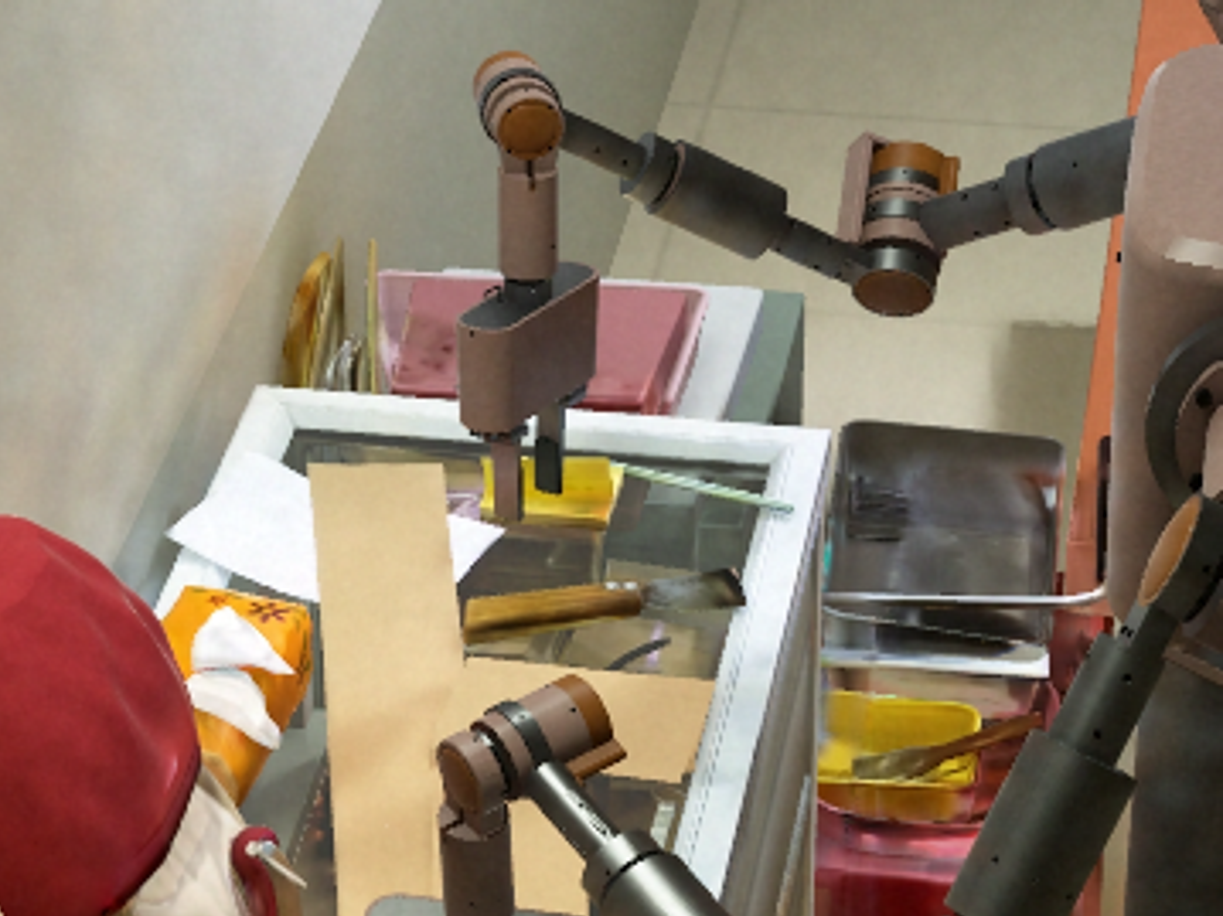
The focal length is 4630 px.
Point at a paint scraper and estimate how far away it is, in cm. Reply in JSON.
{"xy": [526, 607], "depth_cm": 350.2}
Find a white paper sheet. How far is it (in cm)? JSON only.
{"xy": [270, 526], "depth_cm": 363.9}
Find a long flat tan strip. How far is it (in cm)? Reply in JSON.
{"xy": [400, 553], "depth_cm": 360.9}
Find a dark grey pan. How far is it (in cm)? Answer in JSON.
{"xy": [969, 502], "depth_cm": 452.6}
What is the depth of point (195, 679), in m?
3.30
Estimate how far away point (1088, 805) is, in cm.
257.4
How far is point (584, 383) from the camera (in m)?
3.44
